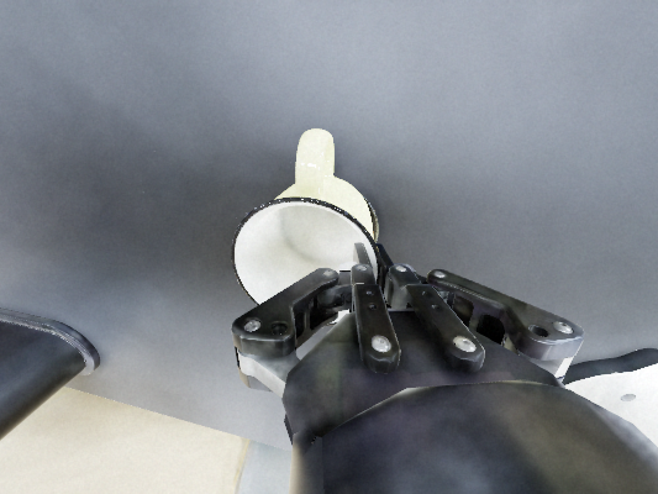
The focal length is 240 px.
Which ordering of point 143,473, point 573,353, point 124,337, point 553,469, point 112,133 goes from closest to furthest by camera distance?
1. point 553,469
2. point 573,353
3. point 112,133
4. point 124,337
5. point 143,473

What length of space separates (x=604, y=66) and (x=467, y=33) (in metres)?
0.10

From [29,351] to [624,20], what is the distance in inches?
29.45

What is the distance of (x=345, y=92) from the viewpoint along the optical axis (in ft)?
0.65

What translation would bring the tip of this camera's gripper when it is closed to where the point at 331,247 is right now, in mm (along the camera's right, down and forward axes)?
(-25, -6, 53)

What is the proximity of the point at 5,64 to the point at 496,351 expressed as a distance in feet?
1.46

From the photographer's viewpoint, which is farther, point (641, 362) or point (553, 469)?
point (641, 362)

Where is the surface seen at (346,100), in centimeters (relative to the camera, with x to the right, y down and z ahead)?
(1.4, -12.2, 20.1)

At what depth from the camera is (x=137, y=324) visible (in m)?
0.37

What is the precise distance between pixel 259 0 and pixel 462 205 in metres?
0.23

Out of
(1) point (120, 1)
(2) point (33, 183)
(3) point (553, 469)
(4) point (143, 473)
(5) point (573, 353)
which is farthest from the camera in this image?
(4) point (143, 473)

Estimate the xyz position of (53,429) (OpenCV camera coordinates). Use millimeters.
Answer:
(-602, 396, 518)

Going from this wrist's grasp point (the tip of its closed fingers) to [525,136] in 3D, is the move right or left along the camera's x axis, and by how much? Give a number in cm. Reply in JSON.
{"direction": "right", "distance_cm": 13.0}

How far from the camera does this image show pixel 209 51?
198 mm

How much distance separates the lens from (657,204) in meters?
0.20

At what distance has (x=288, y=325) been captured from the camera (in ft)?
0.28

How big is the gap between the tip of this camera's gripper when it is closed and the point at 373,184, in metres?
0.09

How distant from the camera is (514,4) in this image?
16.3cm

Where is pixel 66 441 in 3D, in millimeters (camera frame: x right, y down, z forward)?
(-550, 404, 496)

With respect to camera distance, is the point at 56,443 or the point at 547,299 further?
the point at 56,443

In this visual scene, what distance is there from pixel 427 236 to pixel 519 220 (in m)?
0.08

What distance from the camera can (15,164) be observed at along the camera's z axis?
0.27 m

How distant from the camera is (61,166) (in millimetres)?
266

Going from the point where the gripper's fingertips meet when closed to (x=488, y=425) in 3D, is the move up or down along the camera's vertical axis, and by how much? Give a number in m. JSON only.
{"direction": "down", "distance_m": 0.019}

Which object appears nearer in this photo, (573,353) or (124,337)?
(573,353)

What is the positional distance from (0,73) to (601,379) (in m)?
0.70

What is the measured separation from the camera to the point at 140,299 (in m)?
0.35
